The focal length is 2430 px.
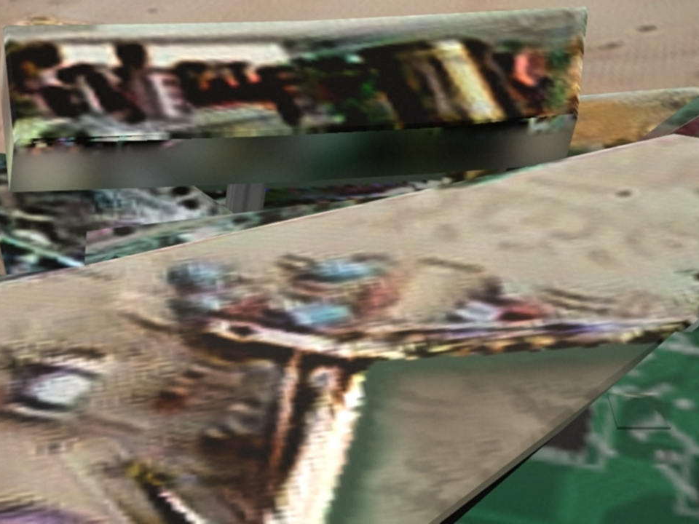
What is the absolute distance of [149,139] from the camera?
51.6 centimetres

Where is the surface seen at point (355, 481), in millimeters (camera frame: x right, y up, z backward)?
(1, -31, -348)

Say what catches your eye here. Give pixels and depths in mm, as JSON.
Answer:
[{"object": "circuit board", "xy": [368, 94], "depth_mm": 539}]

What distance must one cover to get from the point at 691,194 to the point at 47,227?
0.152 metres

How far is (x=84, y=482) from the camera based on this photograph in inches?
14.00

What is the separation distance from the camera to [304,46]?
1.802 ft

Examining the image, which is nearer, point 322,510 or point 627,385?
point 322,510

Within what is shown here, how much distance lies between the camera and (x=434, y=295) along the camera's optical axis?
1.325ft

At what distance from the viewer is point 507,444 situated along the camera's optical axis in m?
0.354

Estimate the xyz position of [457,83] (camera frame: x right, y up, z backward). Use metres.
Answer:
(0.024, 0.040, -0.546)

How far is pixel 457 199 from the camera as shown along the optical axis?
44.1cm

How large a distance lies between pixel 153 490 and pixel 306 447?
0.024 m

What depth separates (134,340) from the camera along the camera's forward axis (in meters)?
0.398

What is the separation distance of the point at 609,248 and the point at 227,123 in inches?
5.21

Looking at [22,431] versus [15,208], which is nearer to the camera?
[22,431]

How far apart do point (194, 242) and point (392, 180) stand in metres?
0.142

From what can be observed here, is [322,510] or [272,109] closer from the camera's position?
[322,510]

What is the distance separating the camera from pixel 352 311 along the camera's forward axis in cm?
40.1
